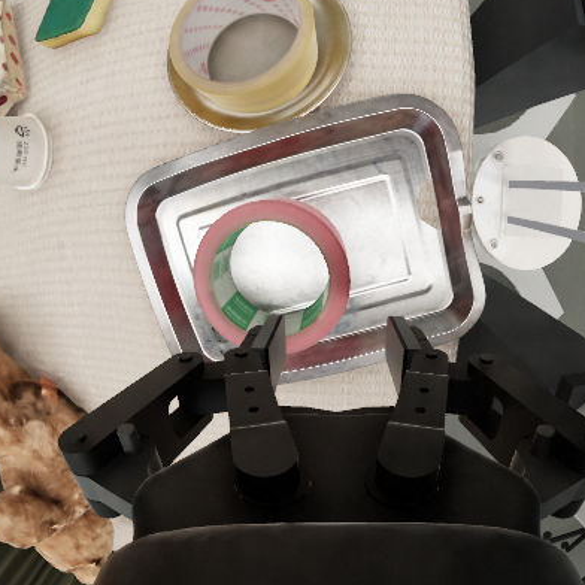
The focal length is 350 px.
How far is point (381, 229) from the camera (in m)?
0.249
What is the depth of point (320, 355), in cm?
26.2
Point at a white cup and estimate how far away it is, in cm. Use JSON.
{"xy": [8, 146], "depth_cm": 17.7}
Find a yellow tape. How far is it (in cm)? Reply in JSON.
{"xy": [190, 30], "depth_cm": 17.5}
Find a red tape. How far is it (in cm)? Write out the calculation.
Location: (212, 255)
Edges: (194, 261), (350, 285)
Apparent size = √((350 - 194)² + (285 - 261)²) = 158 px
Real size ≈ 10.0 cm
Depth = focal length · real size / apparent size = 350 · 10.0 / 158 = 22.2 cm
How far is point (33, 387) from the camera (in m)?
0.239
